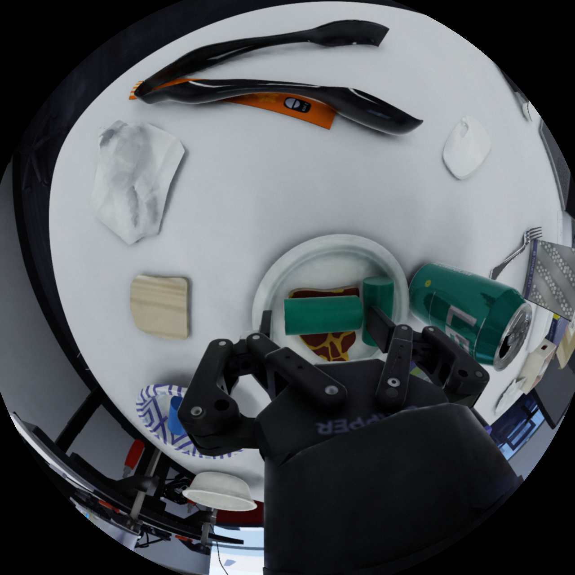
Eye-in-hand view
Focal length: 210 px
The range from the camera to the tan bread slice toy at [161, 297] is 17.8 centimetres.
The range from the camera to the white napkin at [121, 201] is 13.4 centimetres.
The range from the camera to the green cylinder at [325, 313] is 15.3 centimetres.
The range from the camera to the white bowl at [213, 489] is 23.6 centimetres.
